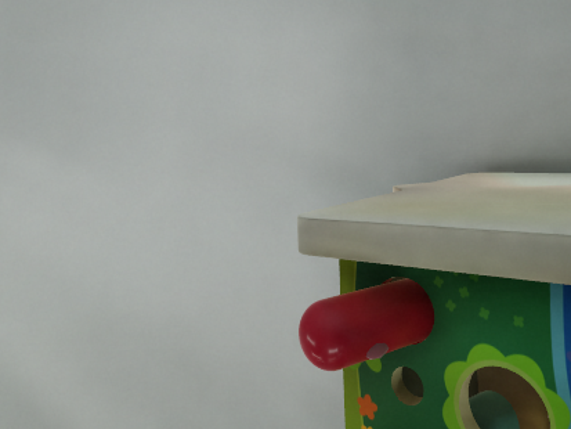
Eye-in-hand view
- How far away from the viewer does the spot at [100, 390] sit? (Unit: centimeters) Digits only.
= 50.8
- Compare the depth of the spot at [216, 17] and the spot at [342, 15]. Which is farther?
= spot at [216, 17]
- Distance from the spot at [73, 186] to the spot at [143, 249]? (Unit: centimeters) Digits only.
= 9.7
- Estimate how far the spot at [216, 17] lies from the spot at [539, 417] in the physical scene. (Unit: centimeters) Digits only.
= 28.2
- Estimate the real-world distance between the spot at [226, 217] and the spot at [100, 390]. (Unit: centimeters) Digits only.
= 19.9
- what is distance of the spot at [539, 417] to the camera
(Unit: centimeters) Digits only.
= 25.1
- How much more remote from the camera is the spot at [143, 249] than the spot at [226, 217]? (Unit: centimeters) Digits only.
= 6.1
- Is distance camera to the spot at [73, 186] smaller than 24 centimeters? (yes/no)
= no
